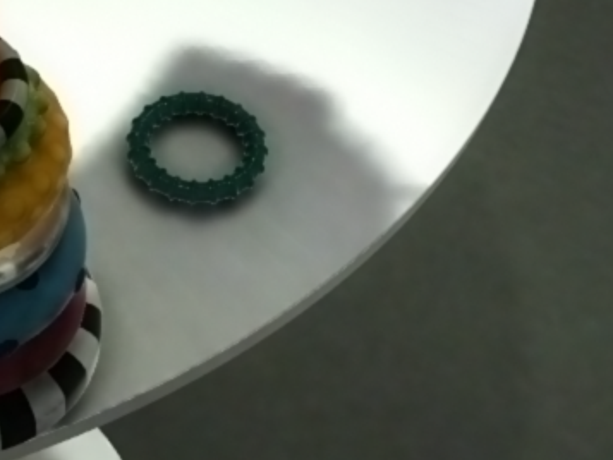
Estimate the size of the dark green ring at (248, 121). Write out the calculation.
True size ~ 6.0 cm
Edges: (129, 147), (266, 147)
Apparent size = 266 - 129 = 137 px
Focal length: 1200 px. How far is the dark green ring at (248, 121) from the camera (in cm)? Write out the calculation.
Depth = focal length * true size / apparent size = 1200 * 6.0 / 137 = 52.6 cm
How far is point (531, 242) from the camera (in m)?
1.826
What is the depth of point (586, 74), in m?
2.052
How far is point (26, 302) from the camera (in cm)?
39.4
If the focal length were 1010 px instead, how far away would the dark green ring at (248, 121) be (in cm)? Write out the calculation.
Depth = focal length * true size / apparent size = 1010 * 6.0 / 137 = 44.2 cm
